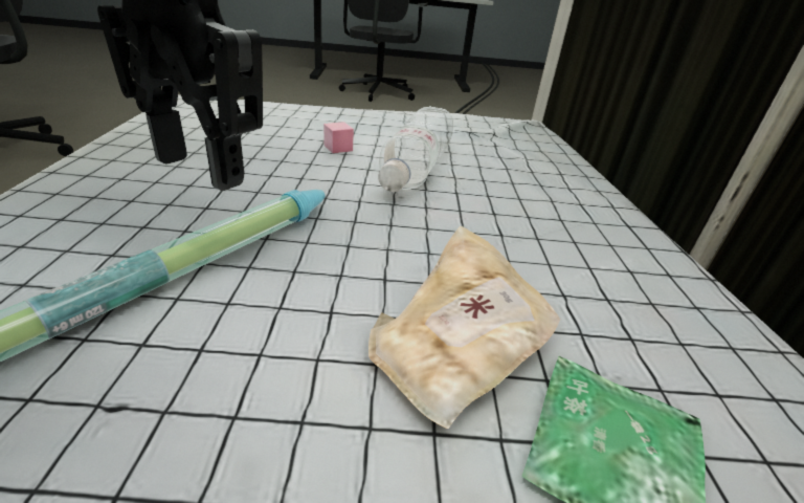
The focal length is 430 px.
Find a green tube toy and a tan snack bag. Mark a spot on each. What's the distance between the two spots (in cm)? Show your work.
Green tube toy: pixel (210, 243), depth ~ 34.7 cm
Tan snack bag: pixel (476, 302), depth ~ 29.0 cm
Offset across the image ~ 20.8 cm
Depth offset = 34.7 - 29.0 = 5.7 cm
Straight-line distance = sqrt(offset across the image**2 + depth offset**2) = sqrt(20.8**2 + 5.7**2) = 21.6 cm
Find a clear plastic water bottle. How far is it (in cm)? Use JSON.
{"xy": [416, 148], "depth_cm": 48.9}
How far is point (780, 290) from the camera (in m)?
0.622
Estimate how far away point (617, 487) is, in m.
0.220
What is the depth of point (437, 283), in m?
0.304
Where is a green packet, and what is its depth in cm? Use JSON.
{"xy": [611, 451], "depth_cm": 23.6}
